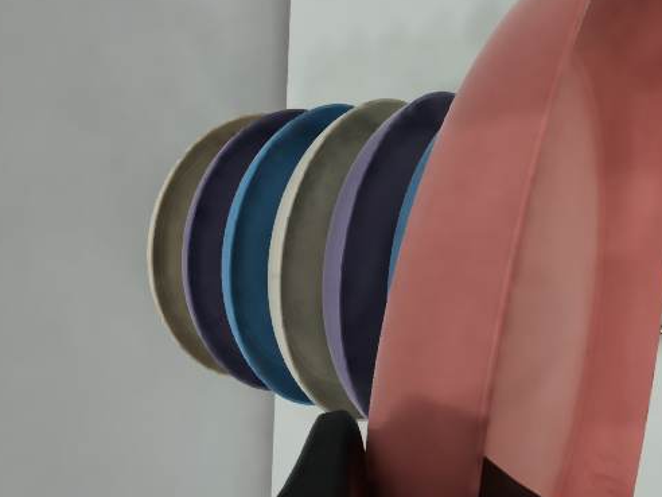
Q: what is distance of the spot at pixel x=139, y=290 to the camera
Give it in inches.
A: 16.1
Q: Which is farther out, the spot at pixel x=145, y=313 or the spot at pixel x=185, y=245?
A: spot at pixel x=145, y=313
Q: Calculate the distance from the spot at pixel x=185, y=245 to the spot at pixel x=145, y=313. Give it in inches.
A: 6.9
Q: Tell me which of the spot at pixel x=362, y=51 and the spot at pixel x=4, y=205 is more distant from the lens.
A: spot at pixel x=362, y=51
